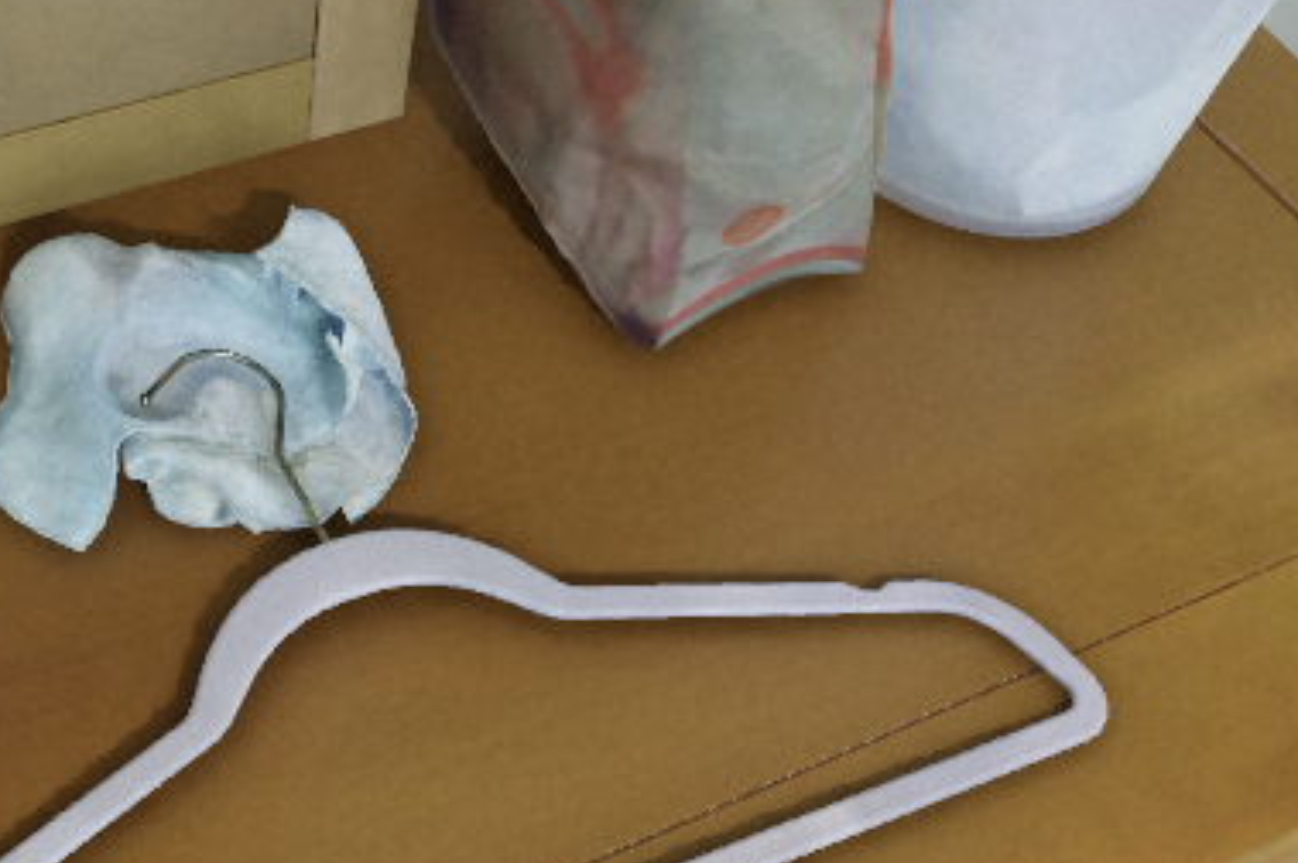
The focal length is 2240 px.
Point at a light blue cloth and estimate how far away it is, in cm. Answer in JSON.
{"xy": [80, 330], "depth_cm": 76.5}
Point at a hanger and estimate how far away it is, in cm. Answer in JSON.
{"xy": [395, 553], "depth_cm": 72.7}
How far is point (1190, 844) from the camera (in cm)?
70.1
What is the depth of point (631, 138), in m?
0.76
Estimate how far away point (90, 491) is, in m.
0.73
